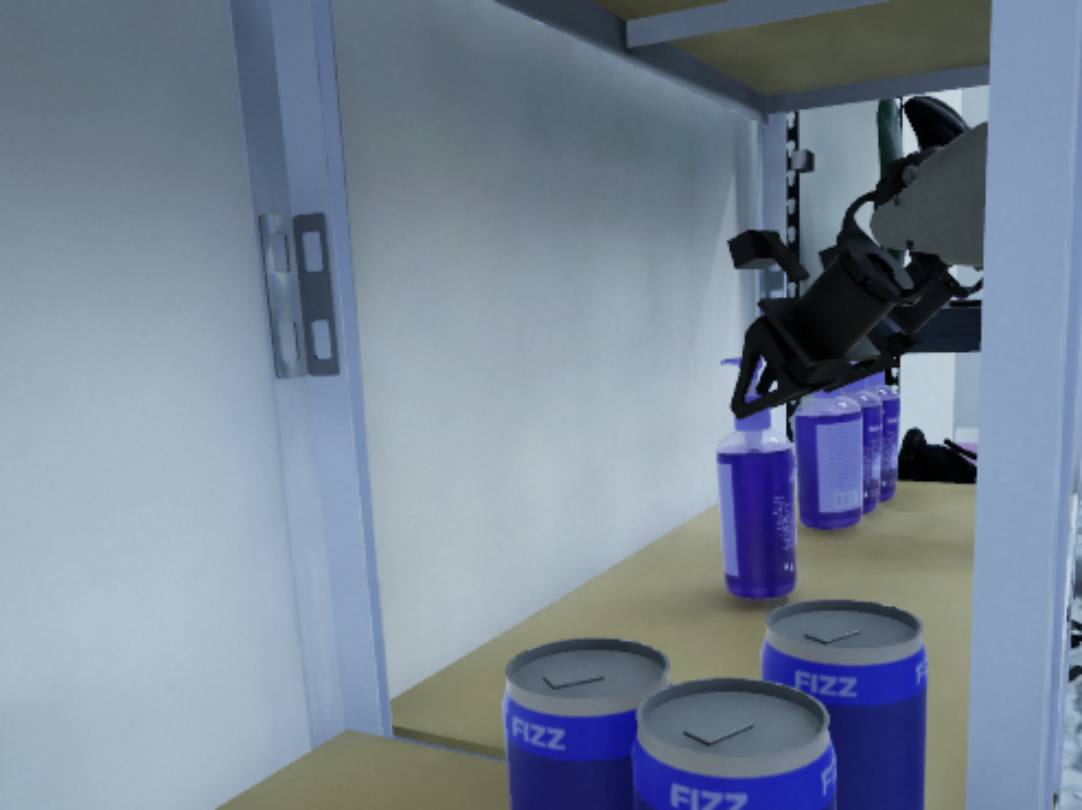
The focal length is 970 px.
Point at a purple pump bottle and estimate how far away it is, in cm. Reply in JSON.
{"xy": [839, 436], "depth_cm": 102.2}
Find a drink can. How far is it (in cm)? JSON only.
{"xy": [721, 806], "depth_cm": 24.9}
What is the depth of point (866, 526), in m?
1.068
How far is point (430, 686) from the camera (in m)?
0.675
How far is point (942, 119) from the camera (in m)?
1.276
